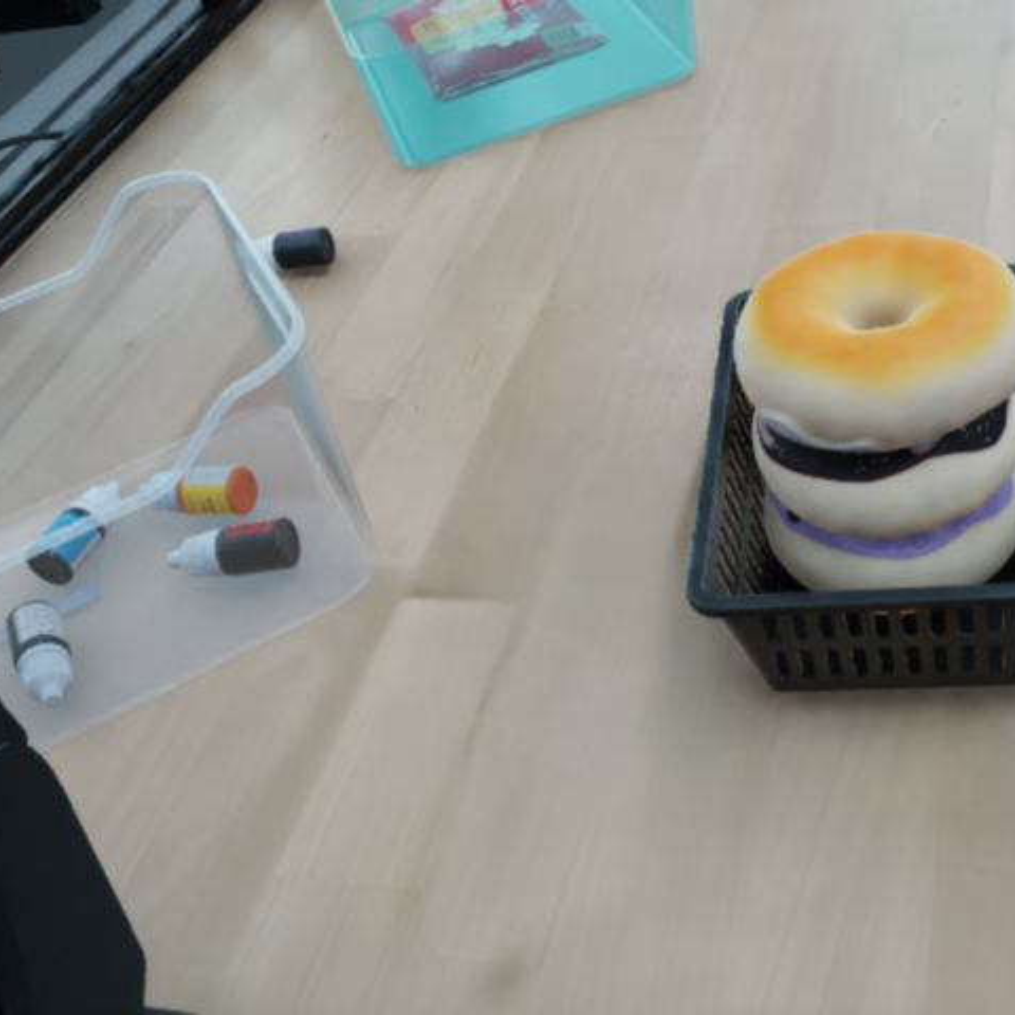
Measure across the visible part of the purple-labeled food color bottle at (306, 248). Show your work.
Actual size ≈ 2.8 cm
Opposite edges: (275, 253), (333, 244)
Apparent size = sqrt((333 - 275)^2 + (253 - 244)^2) = 59 px
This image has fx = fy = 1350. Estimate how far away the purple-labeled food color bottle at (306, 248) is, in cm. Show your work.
Distance = focal length * actual size / apparent size = 1350 * 2.8 / 59 = 64.1 cm
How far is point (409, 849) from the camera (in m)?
0.392
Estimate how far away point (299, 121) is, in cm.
80.2
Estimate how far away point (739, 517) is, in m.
0.416
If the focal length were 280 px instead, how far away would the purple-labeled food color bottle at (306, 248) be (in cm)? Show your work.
Distance = focal length * actual size / apparent size = 280 * 2.8 / 59 = 13.3 cm
